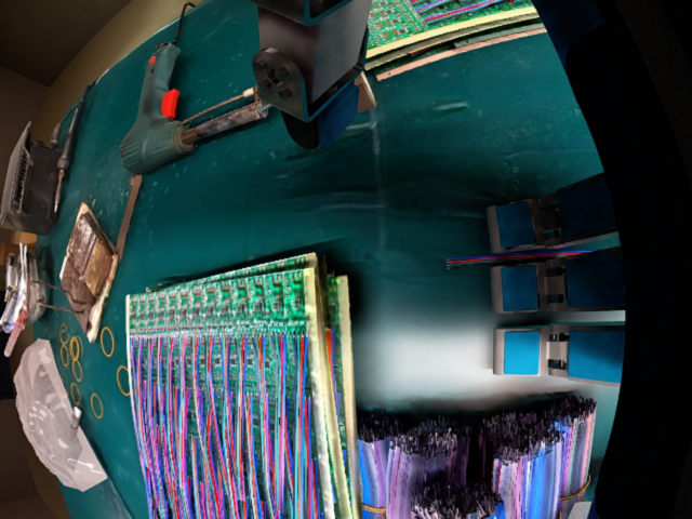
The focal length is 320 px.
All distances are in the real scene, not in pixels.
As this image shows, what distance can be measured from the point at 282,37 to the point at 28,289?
49.5cm

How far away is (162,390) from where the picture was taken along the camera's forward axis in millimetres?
180

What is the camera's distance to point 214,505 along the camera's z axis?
0.458 ft

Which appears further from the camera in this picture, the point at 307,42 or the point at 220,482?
the point at 220,482

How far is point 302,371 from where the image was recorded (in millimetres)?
144

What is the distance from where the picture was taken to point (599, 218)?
10.7 centimetres

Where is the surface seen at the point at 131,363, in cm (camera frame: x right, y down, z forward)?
(-16.1, 7.8, 19.7)

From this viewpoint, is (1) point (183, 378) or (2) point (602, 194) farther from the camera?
(1) point (183, 378)

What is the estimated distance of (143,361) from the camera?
190 millimetres

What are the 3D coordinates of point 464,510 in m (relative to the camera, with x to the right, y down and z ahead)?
(0.042, 0.090, 0.086)

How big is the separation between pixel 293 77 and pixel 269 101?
2.0 cm

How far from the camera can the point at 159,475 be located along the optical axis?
0.531 feet

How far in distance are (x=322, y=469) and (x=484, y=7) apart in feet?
0.930

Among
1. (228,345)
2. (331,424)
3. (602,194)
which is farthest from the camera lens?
(228,345)

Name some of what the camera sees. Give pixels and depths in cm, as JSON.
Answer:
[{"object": "translucent plastic bag", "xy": [66, 454], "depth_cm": 27.4}, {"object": "wired circuit boards", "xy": [258, 421], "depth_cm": 15.3}, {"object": "black soldering station", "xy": [24, 212], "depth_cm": 32.1}, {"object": "dark green soldering gun", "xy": [155, 145], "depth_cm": 24.2}]

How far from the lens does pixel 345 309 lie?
0.541 ft

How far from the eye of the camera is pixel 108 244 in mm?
290

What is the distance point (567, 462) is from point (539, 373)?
0.167ft
